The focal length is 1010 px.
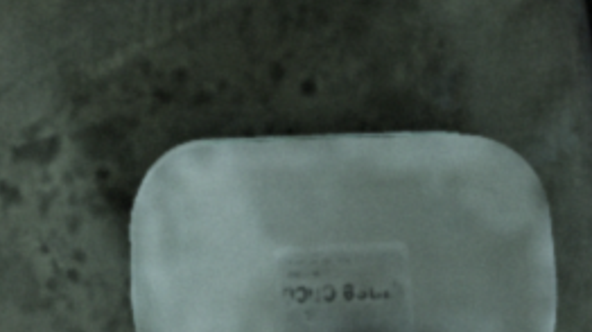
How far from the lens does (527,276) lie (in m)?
0.19

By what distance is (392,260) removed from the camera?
18.8 centimetres

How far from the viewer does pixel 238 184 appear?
18.7 cm

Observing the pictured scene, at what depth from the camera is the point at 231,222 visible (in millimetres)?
186

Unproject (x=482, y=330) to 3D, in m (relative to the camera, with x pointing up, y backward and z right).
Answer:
(-0.030, -0.188, 0.034)

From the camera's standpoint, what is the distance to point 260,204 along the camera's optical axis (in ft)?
0.61

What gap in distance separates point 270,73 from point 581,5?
6.7 centimetres

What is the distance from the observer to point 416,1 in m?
0.21

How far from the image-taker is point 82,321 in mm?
220

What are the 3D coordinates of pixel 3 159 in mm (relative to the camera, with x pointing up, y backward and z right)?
(2, -209, -62)

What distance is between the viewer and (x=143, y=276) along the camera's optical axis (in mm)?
182

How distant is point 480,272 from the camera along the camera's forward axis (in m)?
0.19

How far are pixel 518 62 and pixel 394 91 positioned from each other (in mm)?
27

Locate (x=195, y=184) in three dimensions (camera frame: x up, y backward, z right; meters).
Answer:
(-0.003, -0.186, -0.019)
